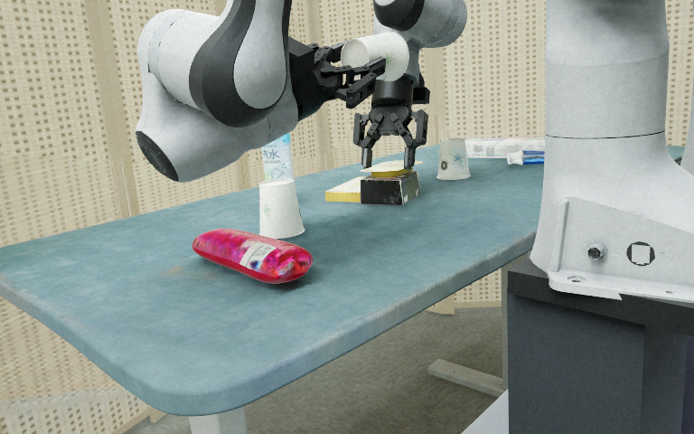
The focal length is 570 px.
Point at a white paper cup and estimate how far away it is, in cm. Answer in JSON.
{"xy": [453, 159], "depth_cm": 120.2}
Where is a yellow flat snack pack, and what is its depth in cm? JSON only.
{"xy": [384, 172], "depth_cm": 101.9}
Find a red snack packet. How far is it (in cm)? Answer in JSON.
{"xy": [247, 249], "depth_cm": 69.5}
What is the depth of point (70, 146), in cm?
141.4
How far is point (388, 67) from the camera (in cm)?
81.1
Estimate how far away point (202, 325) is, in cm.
57.4
